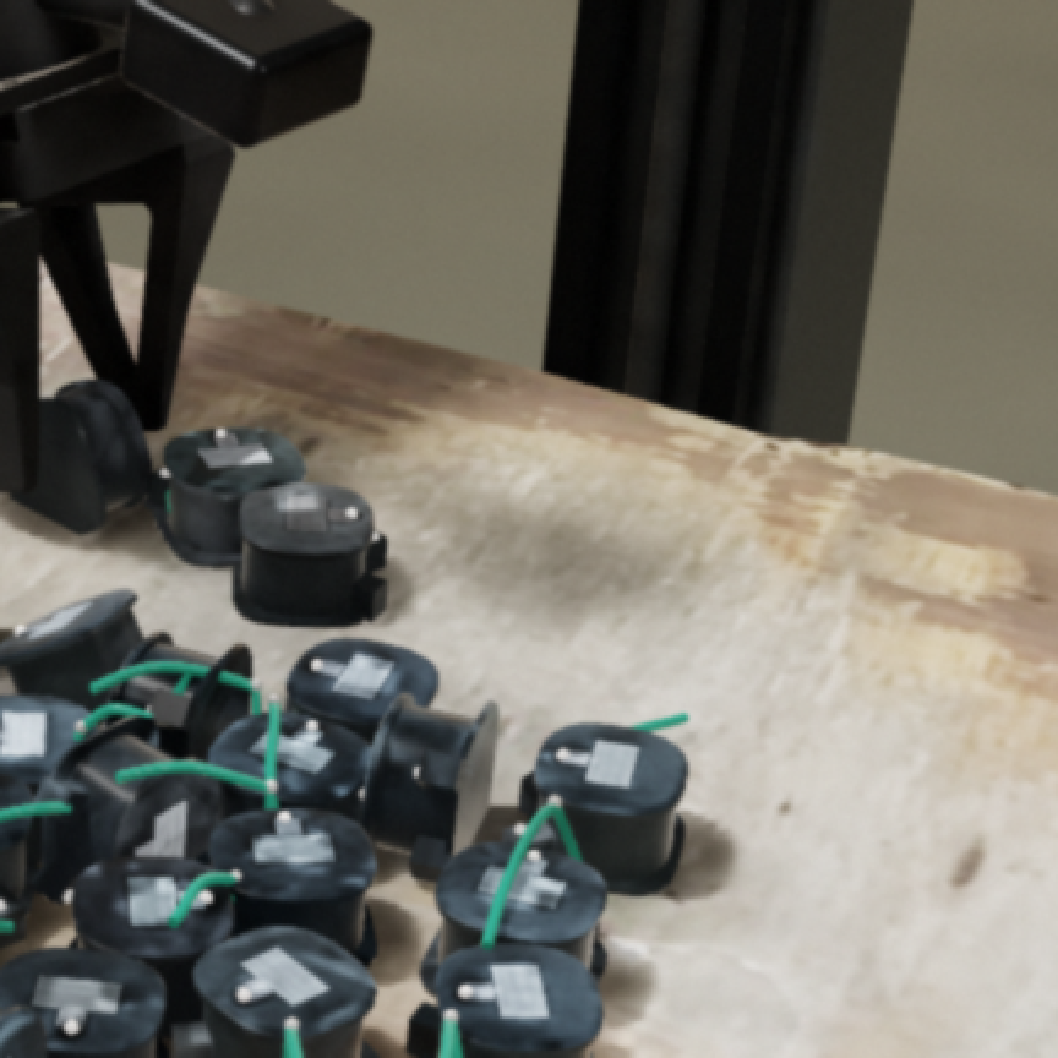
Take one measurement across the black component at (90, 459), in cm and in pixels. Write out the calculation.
True span ≈ 3.8 cm
Endpoints: (69, 528), (114, 385)
Apparent span = √((114 − 69)² + (528 − 385)²) = 150 px
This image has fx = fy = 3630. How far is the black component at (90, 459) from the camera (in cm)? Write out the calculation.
Distance from the camera = focal length × true span / apparent span = 3630 × 3.8 / 150 = 92.0 cm
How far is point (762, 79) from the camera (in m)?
1.349
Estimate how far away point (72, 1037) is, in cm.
69.6
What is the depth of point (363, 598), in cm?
87.3
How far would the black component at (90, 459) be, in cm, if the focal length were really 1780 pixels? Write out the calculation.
Distance from the camera = focal length × true span / apparent span = 1780 × 3.8 / 150 = 45.1 cm
